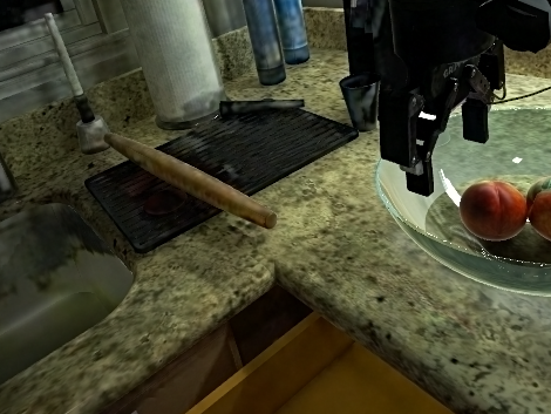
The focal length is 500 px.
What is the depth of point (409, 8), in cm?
35.8
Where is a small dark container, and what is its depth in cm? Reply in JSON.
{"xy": [360, 89], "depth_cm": 80.4}
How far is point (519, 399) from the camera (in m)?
0.398
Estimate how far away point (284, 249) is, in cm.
62.5
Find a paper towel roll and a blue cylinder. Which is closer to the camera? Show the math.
Paper towel roll: at (172, 70), depth ~ 98.4 cm
Blue cylinder: at (271, 55), depth ~ 112.1 cm
Compare the depths: 98.4 < 112.1
Closer: paper towel roll
